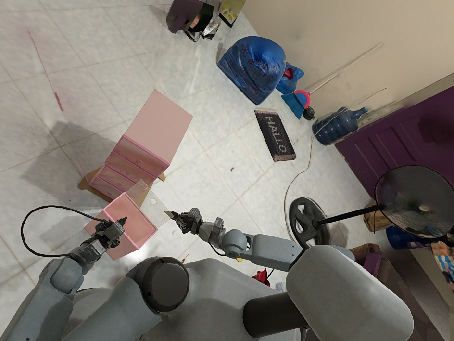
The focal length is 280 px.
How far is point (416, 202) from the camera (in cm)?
151.7
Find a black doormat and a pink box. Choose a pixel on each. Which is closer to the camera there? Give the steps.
Black doormat: at (266, 122), depth: about 238.7 cm
Pink box: at (144, 142), depth: about 102.5 cm
Compare the depths: 102.5 < 238.7
Answer: pink box
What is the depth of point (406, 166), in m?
1.510
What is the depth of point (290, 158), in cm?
238.3
